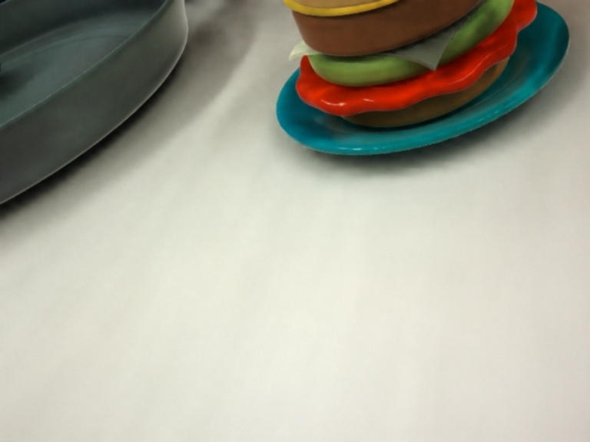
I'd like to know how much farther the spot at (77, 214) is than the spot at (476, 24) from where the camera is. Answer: ~0.054 m
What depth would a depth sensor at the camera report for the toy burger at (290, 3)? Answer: ~0.190 m
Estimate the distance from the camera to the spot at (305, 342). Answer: ~0.145 m
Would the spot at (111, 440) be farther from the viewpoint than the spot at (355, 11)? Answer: no
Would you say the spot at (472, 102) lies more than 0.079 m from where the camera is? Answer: yes
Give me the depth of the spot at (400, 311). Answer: ~0.143 m
